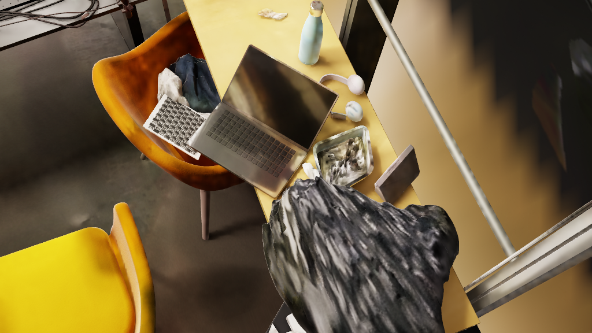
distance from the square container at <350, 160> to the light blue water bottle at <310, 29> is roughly 42 cm
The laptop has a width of 33 cm.
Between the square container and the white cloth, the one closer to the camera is the square container.
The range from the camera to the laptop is 181 cm.
